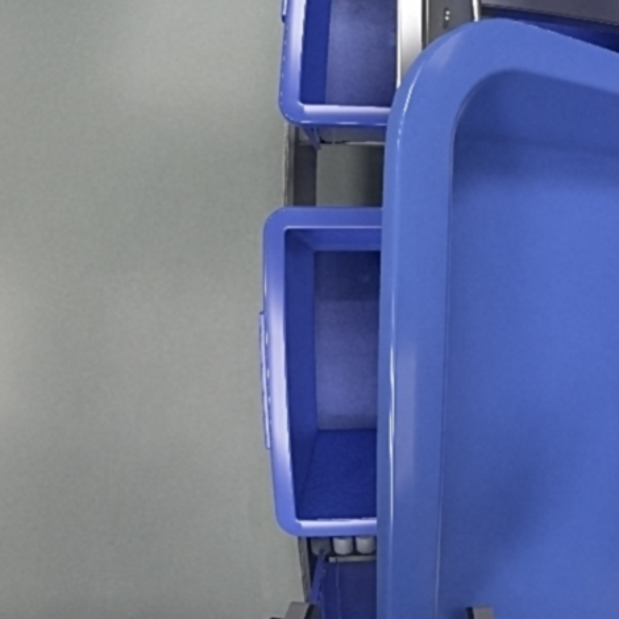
**Measured from the camera, is pixel 397,325 farther than pixel 524,457? True or false?**
False.

**Depth reading at pixel 275,473, in mm? Tell me briefly.**
Relative to the camera, pixel 275,473 sits at a depth of 512mm.

**Which of these two is further from the camera: pixel 106,216, pixel 481,491? Tell me briefly.**
Of the pair pixel 106,216 and pixel 481,491, the one farther out is pixel 106,216.

**Which is more close to camera, pixel 457,275 or pixel 275,322? Tell me briefly.**
Looking at pixel 457,275 and pixel 275,322, the camera sits closer to pixel 457,275.

**Tell me how far it is between pixel 524,457 and pixel 275,473. (Unit: mm) Tell me briefly.**
A string stretched from pixel 524,457 to pixel 275,473 would measure 394mm.

**Find the real distance, not the image one, between pixel 457,275 and pixel 397,325. (Unit: mm) Tell me briefly.**
The distance of pixel 457,275 from pixel 397,325 is about 43mm.

**What is the true 3D distance from pixel 481,491 to pixel 106,216, in mm? Tell me briefly.**
Straight-line distance, pixel 481,491 to pixel 106,216: 846mm.

